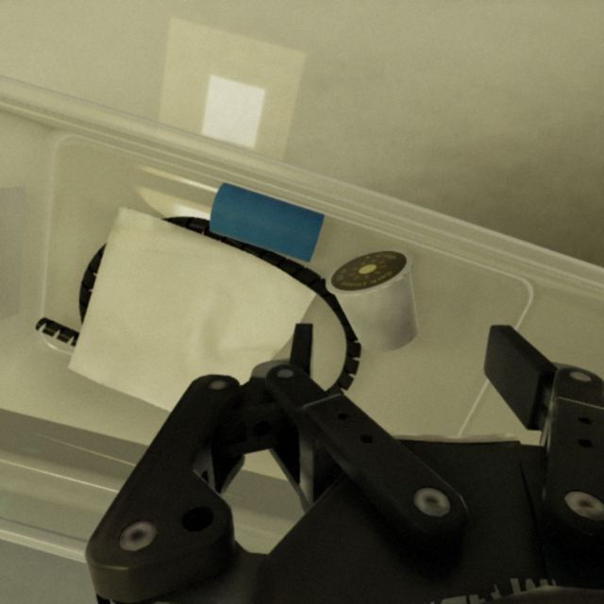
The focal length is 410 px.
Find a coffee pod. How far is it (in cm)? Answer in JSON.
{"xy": [377, 281], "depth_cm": 21.0}
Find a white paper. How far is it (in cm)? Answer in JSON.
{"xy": [166, 313], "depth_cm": 26.0}
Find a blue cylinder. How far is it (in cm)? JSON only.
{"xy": [296, 226], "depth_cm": 21.9}
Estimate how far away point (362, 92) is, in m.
0.222
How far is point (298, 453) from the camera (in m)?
0.119
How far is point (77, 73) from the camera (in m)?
0.228
